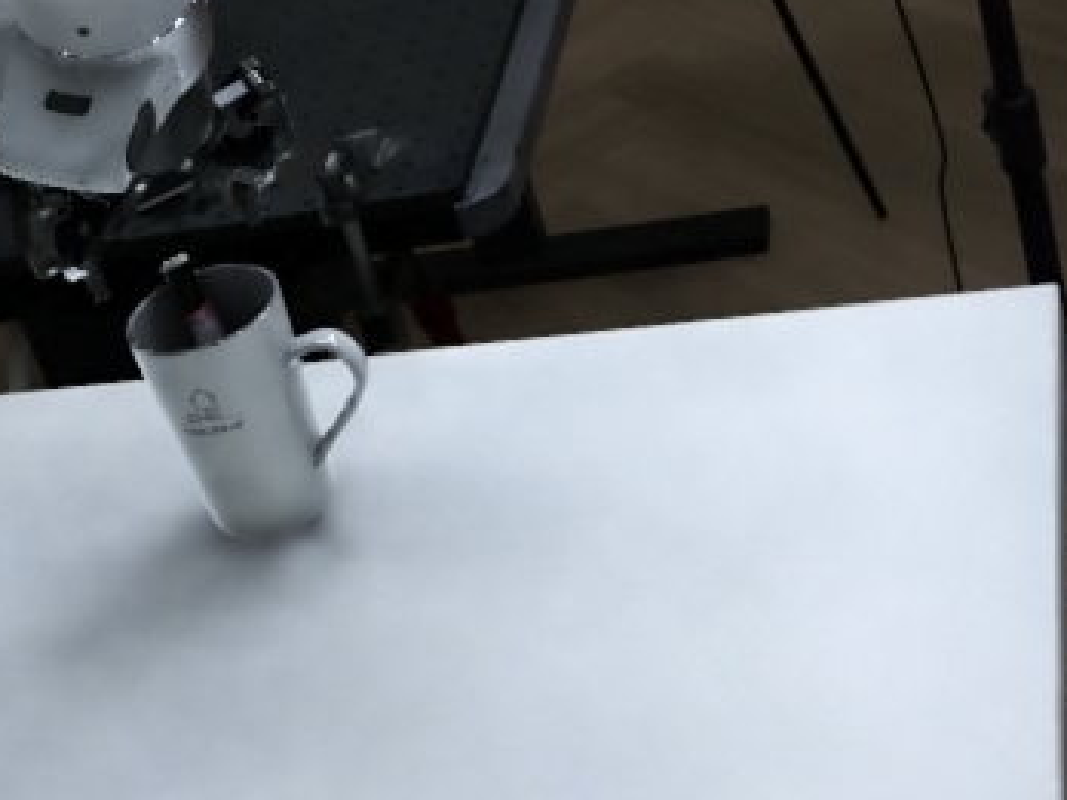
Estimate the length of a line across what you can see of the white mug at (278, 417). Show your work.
Physical span ≈ 14.3 cm
Edge pixels: (205, 270), (324, 508)
Span in the image = √((324 − 205)² + (508 − 270)²) = 266 px
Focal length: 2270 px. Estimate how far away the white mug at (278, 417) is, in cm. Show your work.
Distance from the camera = focal length × physical span ÷ span in the image = 2270 × 14.3 ÷ 266 = 122.0 cm
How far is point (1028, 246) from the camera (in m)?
1.558
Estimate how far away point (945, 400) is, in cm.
112.9
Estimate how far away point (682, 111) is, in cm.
300.1
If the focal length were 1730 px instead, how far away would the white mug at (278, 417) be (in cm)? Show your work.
Distance from the camera = focal length × physical span ÷ span in the image = 1730 × 14.3 ÷ 266 = 93.0 cm
